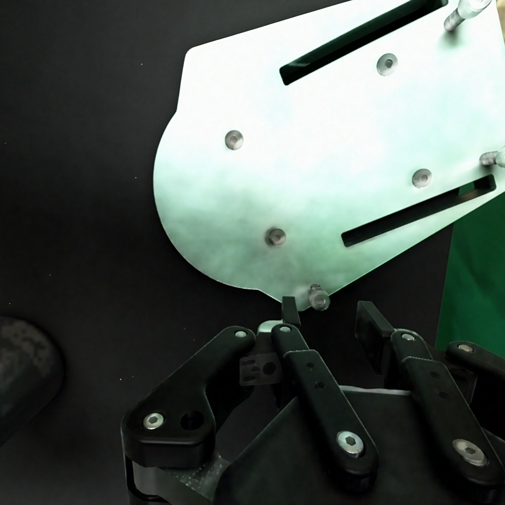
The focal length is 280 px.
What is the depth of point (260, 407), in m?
0.255
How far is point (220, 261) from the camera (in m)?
0.204
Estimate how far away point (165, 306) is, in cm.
23.9
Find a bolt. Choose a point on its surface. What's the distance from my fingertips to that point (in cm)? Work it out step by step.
Where the fingertips would meet: at (323, 313), depth ~ 16.3 cm
Bolt: at (323, 299), depth ~ 18.3 cm
Forward = object depth - fingertip depth = 18.3 - 16.3 = 2.0 cm
Right of the fingertips ~ 0.5 cm
Down from the fingertips ~ -0.5 cm
Straight-line distance = sqrt(forward**2 + right**2 + down**2) = sqrt(2.0**2 + 0.5**2 + (-0.5)**2) = 2.1 cm
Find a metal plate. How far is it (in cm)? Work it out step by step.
Position in the image: (336, 139)
Edges: (299, 15), (375, 268)
Size in pixels = sqrt((375 - 299)**2 + (268 - 15)**2) = 264 px
Real size ~ 16.3 cm
Depth = focal length * real size / size in pixels = 280 * 16.3 / 264 = 17.3 cm
